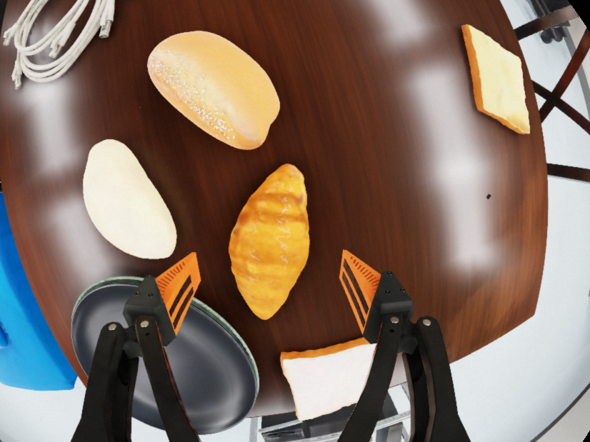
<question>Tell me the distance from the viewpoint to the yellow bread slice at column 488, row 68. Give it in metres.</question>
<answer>0.186 metres.</answer>
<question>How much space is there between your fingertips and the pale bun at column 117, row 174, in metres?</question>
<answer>0.145 metres.</answer>
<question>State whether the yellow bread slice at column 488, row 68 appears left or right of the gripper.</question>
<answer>Right.</answer>
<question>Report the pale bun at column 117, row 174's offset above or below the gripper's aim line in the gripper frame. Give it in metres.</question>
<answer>Up 0.070 metres.</answer>
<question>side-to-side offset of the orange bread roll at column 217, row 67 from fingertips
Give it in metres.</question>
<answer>Left 0.036 metres.</answer>
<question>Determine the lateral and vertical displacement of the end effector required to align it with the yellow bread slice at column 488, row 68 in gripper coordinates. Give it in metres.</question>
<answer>Right 0.261 metres; up 0.203 metres.</answer>
